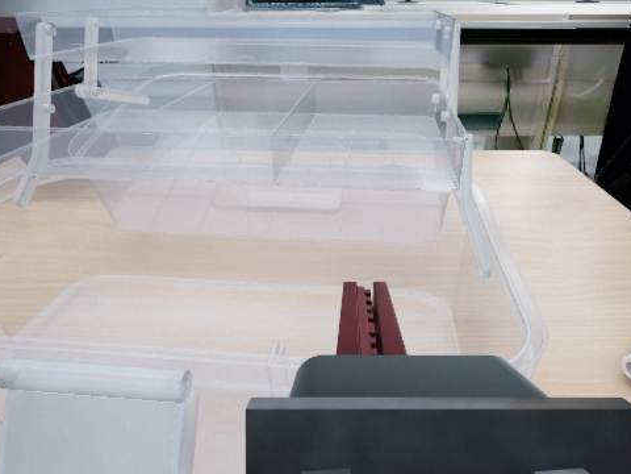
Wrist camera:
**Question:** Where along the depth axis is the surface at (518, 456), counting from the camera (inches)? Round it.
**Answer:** Approx. 1 inch.

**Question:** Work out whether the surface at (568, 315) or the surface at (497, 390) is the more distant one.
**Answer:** The surface at (568, 315).

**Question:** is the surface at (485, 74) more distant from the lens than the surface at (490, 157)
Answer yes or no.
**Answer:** Yes.

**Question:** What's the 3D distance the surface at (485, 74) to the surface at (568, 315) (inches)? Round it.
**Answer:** Approx. 53 inches.

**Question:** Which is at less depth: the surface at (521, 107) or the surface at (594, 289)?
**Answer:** The surface at (594, 289).

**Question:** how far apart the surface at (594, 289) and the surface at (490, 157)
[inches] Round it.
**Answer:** Approx. 12 inches.

